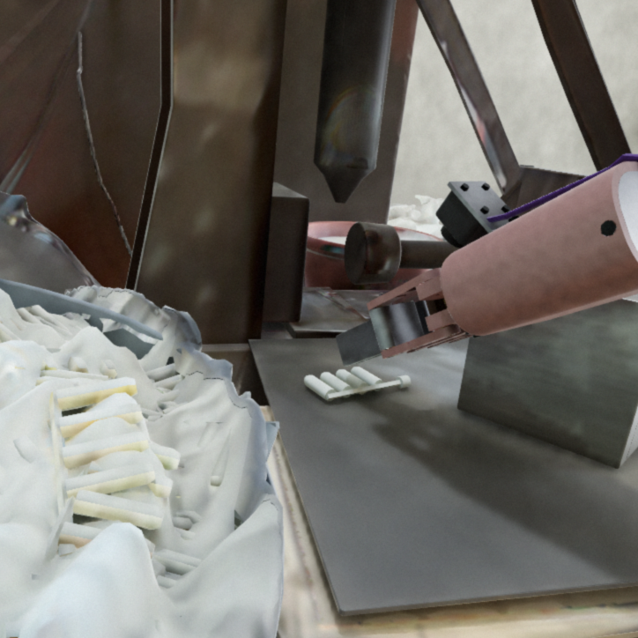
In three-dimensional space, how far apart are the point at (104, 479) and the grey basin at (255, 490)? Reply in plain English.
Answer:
Approximately 52 mm.
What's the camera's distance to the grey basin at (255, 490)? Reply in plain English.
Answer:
About 207 mm.
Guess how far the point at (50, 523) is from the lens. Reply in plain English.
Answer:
180 mm or so.
